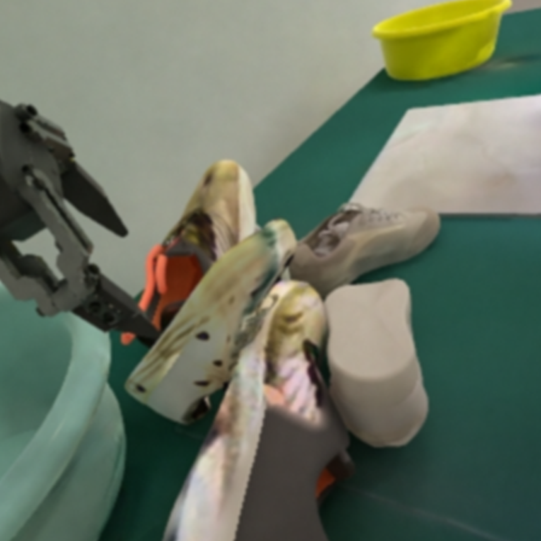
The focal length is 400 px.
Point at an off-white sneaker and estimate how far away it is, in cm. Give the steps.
Pixel: (371, 369)
Edge pixels: (331, 372), (416, 358)
Size in the image = √((416 - 331)² + (372 - 358)²) = 86 px
Real size ≈ 6.4 cm
Distance from the camera = focal length · real size / size in the image = 400 · 6.4 / 86 = 29.8 cm
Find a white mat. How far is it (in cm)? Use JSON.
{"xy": [540, 180], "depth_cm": 62.8}
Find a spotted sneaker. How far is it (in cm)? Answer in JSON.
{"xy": [178, 393], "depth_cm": 38.2}
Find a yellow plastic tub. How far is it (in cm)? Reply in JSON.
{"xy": [430, 55], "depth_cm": 113.2}
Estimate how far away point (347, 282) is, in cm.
53.9
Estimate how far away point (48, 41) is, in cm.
62.4
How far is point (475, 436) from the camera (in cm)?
35.0
